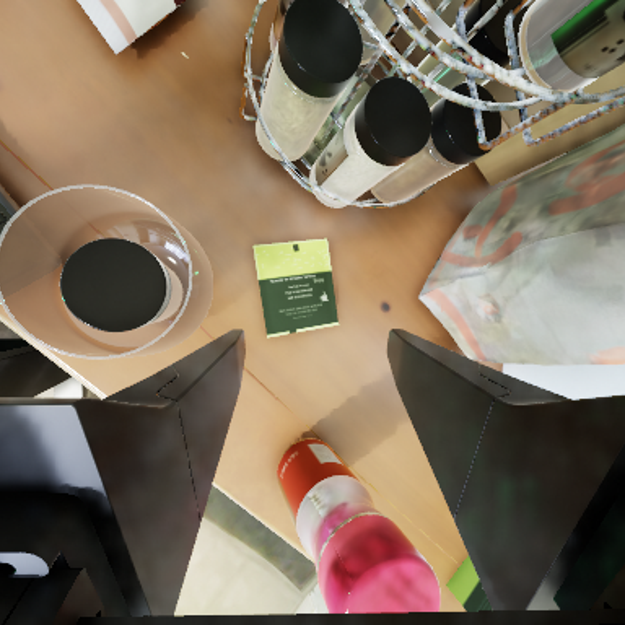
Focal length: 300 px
(1) Using the camera on my hand, how far up or down is the wire spice rack at (420, 5) from where I point (centimetres)?
Solution: 10.1 centimetres up
(2) What's the distance to the green packet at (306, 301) from the camera position (centimetres)?
Solution: 25.3 centimetres
(3) How far across, left or right, is the spice jar at (282, 111) from the jaws (centimetres)?
Solution: 1.5 centimetres left
(4) To grab the wire spice rack at (420, 5), do I steer left or right?
Solution: right
(5) What's the move from fingertips to point (422, 521), per gripper axis (centimetres)?
Solution: 11.8 centimetres right, then 25.5 centimetres down, then 9.2 centimetres forward
(6) right shift needed to reach point (54, 181)? Return a boolean.
Solution: false
(7) Looking down the gripper's axis, how far ahead of the tips is the spice jar at (282, 111) (centimetres)?
Solution: 11.6 centimetres
(8) My hand camera: how far up or down to the spice jar at (282, 111) from my aim (centimetres)?
Solution: 9.3 centimetres up
